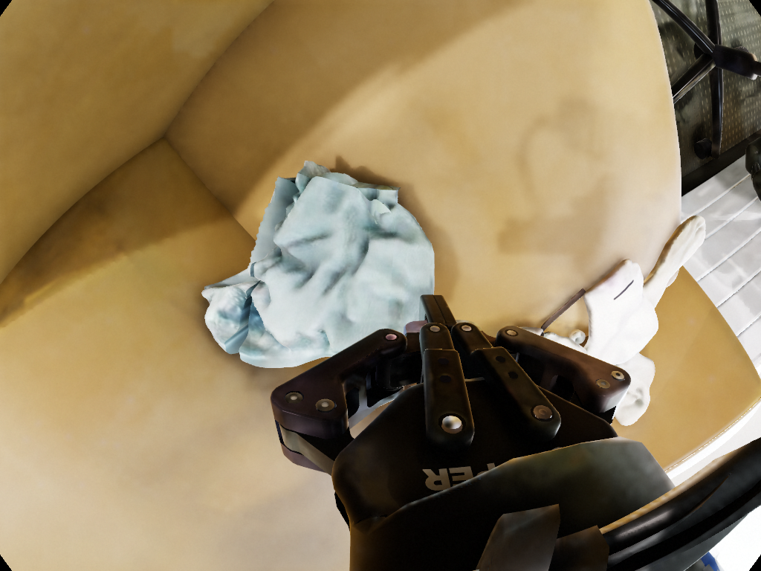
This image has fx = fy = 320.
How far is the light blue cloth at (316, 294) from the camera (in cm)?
23.1
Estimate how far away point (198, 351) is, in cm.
21.4
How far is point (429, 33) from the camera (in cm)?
16.8
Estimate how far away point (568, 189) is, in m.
0.232
